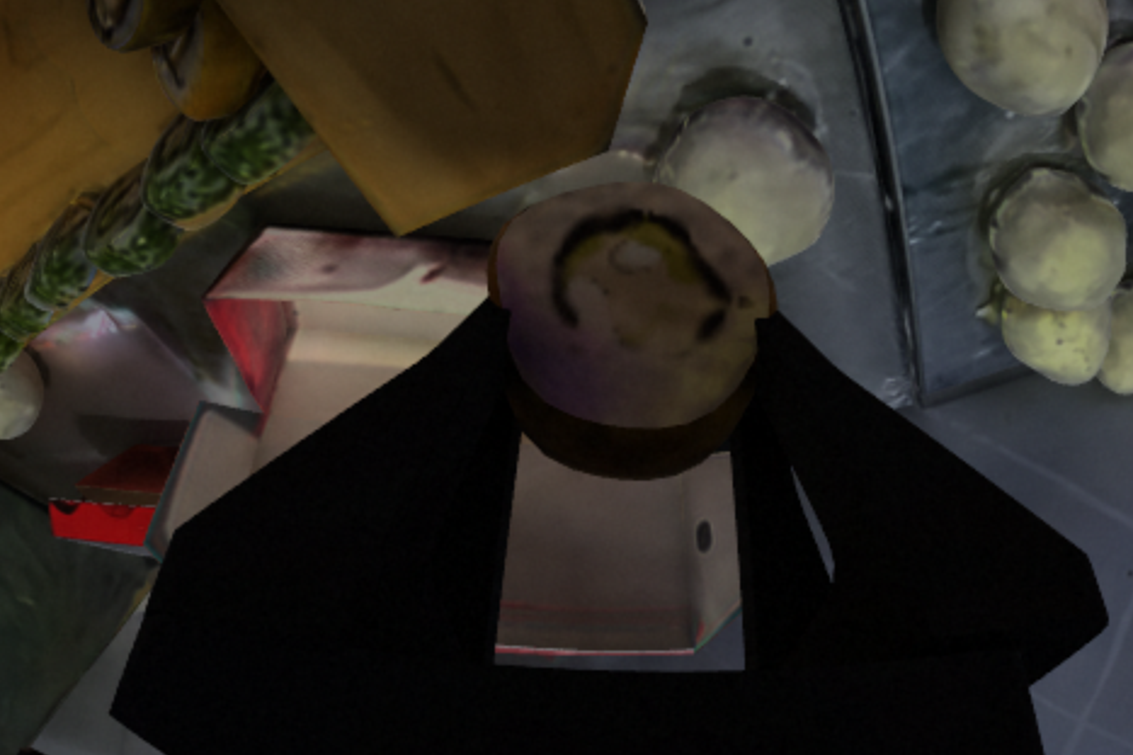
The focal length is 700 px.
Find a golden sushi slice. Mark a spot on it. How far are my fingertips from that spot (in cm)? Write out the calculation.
Where the fingertips would meet: pixel (630, 308), depth ~ 12.1 cm
Golden sushi slice: pixel (600, 379), depth ~ 9.5 cm
Ahead = object depth - fingertip depth = 9.5 - 12.1 = -2.6 cm
Right of the fingertips ~ -0.4 cm
Down from the fingertips ~ 1.0 cm
Total distance = sqrt(ahead**2 + right**2 + down**2) = sqrt((-2.6)**2 + (-0.4)**2 + 1.0**2) = 2.8 cm
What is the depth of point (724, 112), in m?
0.236
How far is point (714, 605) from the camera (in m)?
0.294
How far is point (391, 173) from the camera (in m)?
0.172
